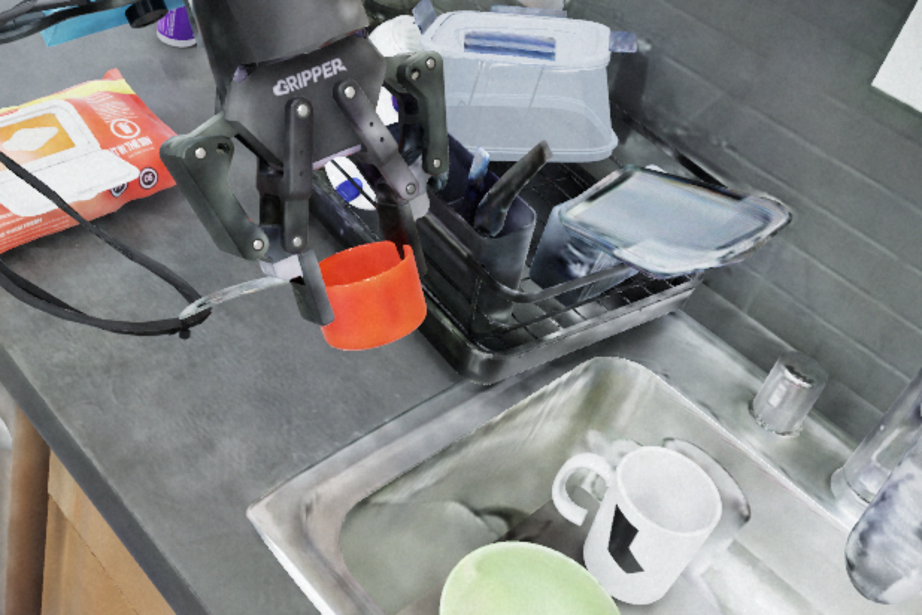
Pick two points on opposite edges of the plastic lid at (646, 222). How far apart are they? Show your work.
Actual span: about 16.1 cm
Opposite edges: (569, 203), (757, 250)
Apparent span = sqrt((757 - 569)^2 + (250 - 203)^2) = 194 px
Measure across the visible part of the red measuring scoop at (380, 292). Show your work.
Actual span: about 4.4 cm
Opposite edges: (331, 305), (420, 283)
Apparent span = sqrt((420 - 331)^2 + (305 - 283)^2) = 92 px
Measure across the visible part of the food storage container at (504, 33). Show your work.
Actual span: about 20.0 cm
Opposite edges: (418, 24), (636, 48)
Apparent span = sqrt((636 - 418)^2 + (48 - 24)^2) = 219 px
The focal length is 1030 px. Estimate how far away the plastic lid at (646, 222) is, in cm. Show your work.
Depth = focal length * actual span / apparent span = 1030 * 16.1 / 194 = 85.5 cm
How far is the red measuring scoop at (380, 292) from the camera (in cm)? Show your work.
Depth = focal length * actual span / apparent span = 1030 * 4.4 / 92 = 49.3 cm
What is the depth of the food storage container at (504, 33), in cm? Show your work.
Depth = focal length * actual span / apparent span = 1030 * 20.0 / 219 = 94.1 cm
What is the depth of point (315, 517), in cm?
70.4
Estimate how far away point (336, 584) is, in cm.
66.4
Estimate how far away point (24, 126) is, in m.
0.88
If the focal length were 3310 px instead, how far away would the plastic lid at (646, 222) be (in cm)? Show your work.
Depth = focal length * actual span / apparent span = 3310 * 16.1 / 194 = 274.7 cm
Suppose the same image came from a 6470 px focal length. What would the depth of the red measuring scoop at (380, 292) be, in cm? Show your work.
Depth = focal length * actual span / apparent span = 6470 * 4.4 / 92 = 309.4 cm
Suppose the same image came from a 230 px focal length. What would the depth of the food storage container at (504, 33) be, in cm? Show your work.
Depth = focal length * actual span / apparent span = 230 * 20.0 / 219 = 21.0 cm
